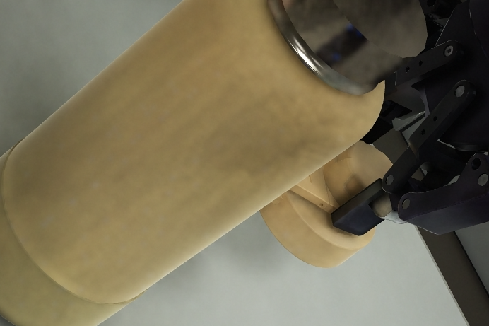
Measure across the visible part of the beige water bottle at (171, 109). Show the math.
Real size: about 8.7 cm
Opposite edges: (128, 48), (248, 217)
Size in pixels = sqrt((248 - 128)^2 + (217 - 48)^2) = 207 px
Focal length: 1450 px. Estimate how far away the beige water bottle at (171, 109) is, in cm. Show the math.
Distance from the camera = focal length * real size / size in pixels = 1450 * 8.7 / 207 = 60.9 cm
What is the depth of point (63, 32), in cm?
80.9
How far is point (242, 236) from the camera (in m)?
0.828
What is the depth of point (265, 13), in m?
0.561
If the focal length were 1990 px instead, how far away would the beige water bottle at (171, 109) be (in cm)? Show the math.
Distance from the camera = focal length * real size / size in pixels = 1990 * 8.7 / 207 = 83.6 cm
